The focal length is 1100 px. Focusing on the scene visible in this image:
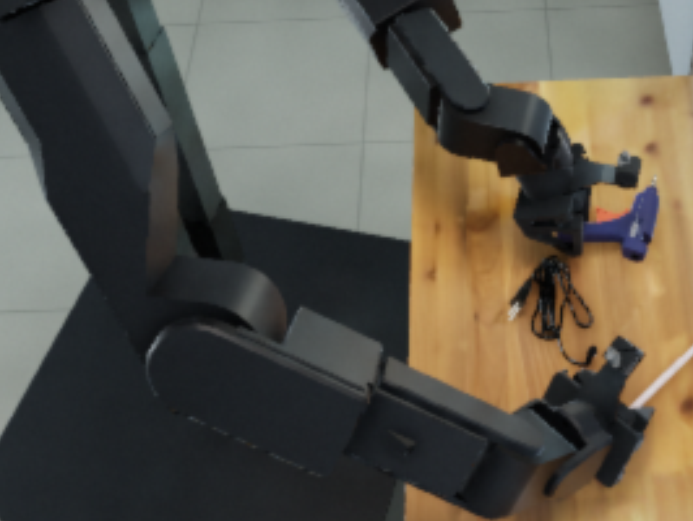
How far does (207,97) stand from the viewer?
2.481 meters

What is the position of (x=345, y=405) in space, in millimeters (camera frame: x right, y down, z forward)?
(0, 109, 850)

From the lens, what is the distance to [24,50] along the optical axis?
2.617ft

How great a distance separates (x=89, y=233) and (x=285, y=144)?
1.541 metres

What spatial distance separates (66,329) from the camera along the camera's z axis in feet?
6.051

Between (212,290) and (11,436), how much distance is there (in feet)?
3.215

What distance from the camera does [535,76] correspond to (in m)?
2.395

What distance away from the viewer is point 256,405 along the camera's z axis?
0.859 m

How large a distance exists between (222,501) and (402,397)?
806 mm

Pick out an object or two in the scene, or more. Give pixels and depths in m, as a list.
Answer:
- blue glue gun [642,220]: 1.211 m
- black power cord [545,267]: 1.188 m

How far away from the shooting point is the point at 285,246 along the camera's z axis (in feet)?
6.191

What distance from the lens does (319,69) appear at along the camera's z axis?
98.14 inches

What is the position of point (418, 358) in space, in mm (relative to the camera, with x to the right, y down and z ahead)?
(77, 103, 1175)

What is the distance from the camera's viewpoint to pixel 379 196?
7.380ft
